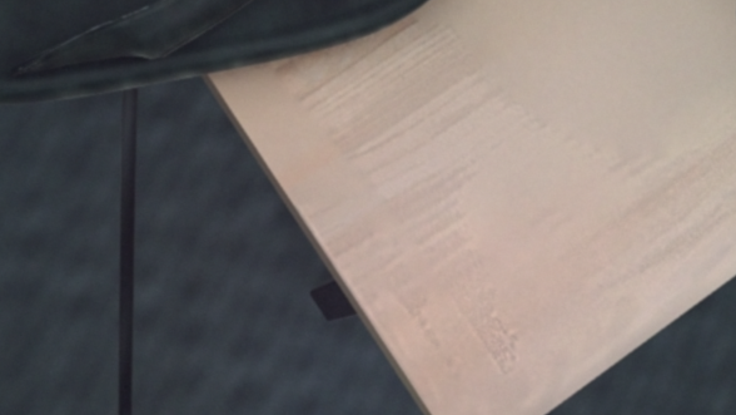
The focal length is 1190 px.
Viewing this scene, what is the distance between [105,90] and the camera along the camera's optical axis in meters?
0.498

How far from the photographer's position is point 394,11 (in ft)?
1.698

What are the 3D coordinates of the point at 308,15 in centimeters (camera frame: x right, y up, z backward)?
(-2.5, 8.2, -51.0)

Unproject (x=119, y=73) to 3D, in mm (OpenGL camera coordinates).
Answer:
(-102, 55, -487)

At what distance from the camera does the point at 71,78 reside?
0.483 m

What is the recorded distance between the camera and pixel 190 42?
496 mm

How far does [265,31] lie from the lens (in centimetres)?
50.3

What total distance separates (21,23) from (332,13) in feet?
0.424

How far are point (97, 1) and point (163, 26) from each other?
42mm

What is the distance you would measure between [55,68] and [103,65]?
0.019 m

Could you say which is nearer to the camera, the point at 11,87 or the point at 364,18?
the point at 11,87

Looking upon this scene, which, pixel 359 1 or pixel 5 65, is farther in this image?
pixel 359 1

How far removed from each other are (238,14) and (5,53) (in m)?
0.097

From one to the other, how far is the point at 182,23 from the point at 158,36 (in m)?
0.011

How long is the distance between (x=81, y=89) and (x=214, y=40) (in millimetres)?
58

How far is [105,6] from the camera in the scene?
492 mm

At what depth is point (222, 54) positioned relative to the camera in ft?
1.628

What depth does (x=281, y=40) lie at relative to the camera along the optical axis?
1.649 ft

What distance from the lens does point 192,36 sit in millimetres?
482

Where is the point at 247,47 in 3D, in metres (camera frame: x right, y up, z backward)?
(-0.051, 0.067, -0.499)
